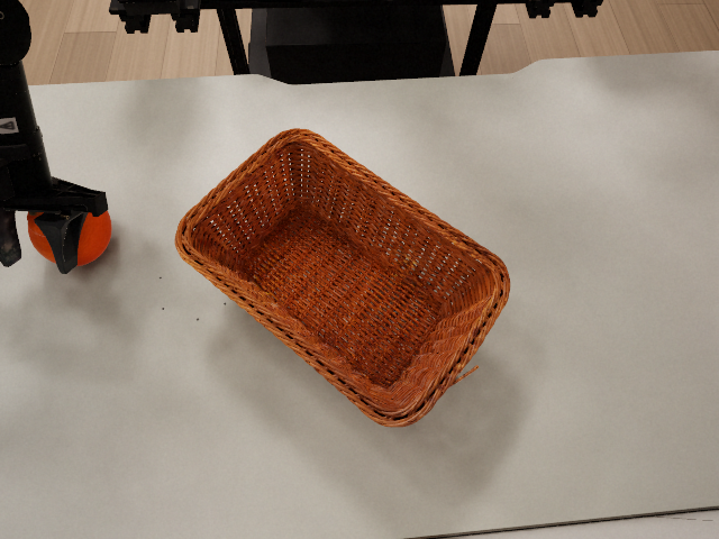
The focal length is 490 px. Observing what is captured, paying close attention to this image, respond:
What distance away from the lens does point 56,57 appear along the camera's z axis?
1738 mm

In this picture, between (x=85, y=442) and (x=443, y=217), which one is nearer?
(x=85, y=442)

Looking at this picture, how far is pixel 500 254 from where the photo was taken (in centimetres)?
58.5

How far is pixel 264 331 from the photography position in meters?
0.539

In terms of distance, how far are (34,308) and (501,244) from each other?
21.25 inches

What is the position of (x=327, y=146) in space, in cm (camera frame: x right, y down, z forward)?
(-3.5, -13.3, 53.1)

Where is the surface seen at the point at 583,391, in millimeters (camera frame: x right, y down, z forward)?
(236, 128, 517)

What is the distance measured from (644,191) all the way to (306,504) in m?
0.550

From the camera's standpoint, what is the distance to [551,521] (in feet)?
1.522

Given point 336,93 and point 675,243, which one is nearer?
point 675,243

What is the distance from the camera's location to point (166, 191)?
615mm

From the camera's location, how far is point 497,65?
1758 millimetres

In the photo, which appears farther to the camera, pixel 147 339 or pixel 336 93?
pixel 336 93

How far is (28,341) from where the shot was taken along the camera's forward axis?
1.737ft

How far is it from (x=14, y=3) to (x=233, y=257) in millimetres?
288

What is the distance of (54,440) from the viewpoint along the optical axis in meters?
0.487

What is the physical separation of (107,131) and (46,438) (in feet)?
1.277
